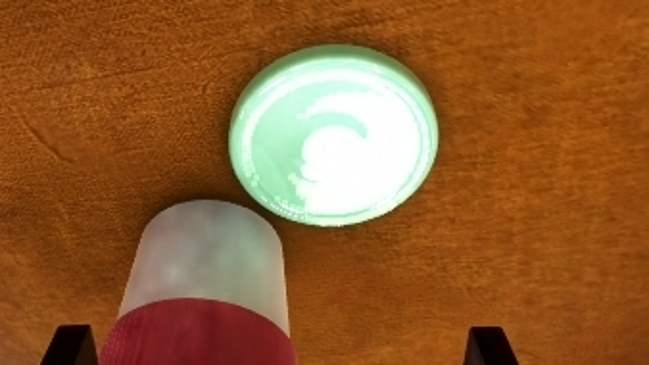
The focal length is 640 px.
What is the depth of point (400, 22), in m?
0.233
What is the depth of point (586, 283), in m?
0.331
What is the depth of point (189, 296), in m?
0.242
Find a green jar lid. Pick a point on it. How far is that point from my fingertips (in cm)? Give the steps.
Where the fingertips would meet: pixel (280, 322), depth ≈ 16.2 cm
Green jar lid: pixel (335, 160), depth ≈ 26.3 cm
Forward = object depth − fingertip depth = 26.3 − 16.2 = 10.1 cm
Right of the fingertips ≈ 2.2 cm
Down from the fingertips ≈ -4.9 cm
Distance = √(forward² + right² + down²) = √(10.1² + 2.2² + (-4.9)²) = 11.4 cm
